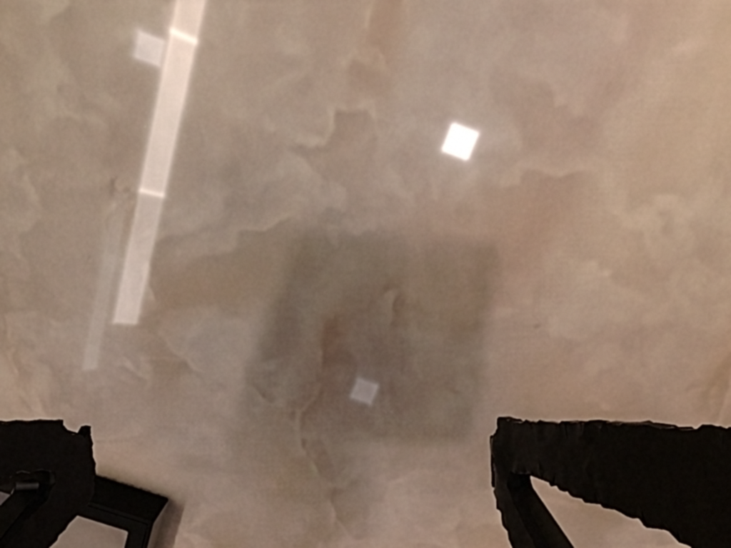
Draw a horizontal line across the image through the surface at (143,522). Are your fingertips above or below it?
Above
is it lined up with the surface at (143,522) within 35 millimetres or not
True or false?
False
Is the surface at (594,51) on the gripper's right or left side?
Right
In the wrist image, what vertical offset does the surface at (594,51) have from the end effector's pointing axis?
101 millimetres up
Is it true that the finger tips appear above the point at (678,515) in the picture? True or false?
True
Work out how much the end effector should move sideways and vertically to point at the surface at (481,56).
49 millimetres right, 101 millimetres up
